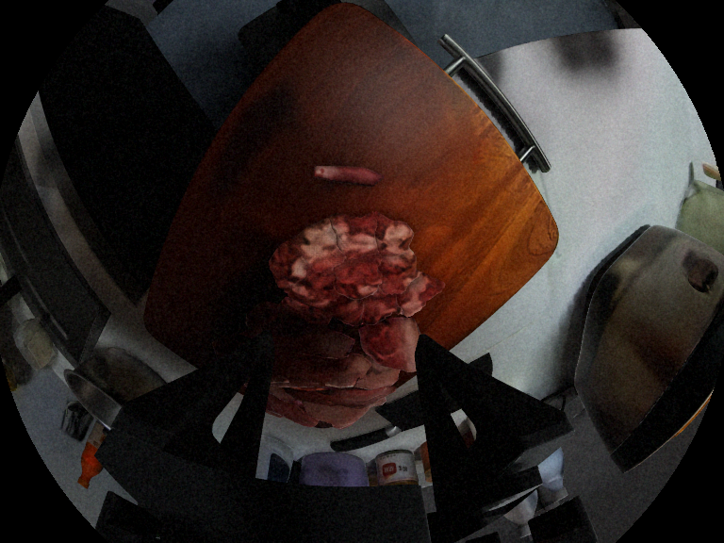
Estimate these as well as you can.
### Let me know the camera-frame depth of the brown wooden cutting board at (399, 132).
Around 0.160 m.

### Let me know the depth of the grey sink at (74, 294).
Around 0.374 m.

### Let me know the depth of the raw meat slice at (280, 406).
Around 0.245 m.

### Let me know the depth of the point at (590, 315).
Around 0.248 m.

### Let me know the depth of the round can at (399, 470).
Around 0.376 m.

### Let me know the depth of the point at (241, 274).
Around 0.205 m.

